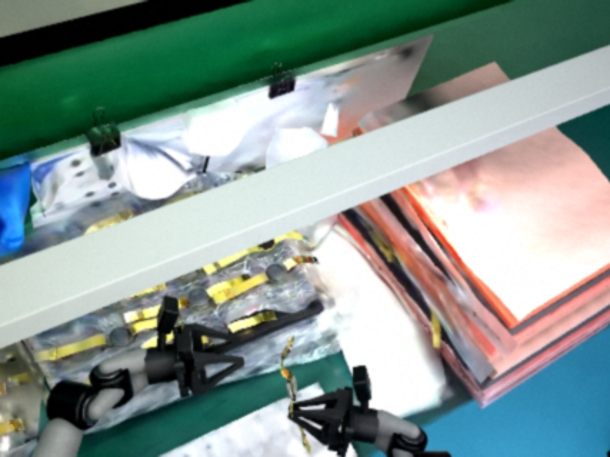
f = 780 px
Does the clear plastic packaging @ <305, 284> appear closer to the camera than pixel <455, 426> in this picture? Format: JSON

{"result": true}

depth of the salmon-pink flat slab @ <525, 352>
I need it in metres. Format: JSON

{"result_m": 1.44}

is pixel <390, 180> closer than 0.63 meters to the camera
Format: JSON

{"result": false}

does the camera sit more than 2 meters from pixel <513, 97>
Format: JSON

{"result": false}

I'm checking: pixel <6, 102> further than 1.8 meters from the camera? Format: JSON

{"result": false}

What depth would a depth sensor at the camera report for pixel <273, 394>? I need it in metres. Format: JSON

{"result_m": 1.51}

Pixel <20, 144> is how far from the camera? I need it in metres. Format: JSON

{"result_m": 1.43}

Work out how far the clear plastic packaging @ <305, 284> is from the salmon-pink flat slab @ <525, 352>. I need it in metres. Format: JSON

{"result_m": 0.43}

